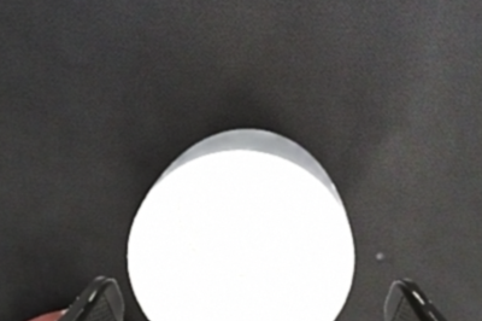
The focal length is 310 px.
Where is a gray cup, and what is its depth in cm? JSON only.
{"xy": [281, 272], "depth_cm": 18.3}
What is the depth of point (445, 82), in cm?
18.0
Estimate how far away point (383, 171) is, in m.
0.19
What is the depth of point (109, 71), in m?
0.18
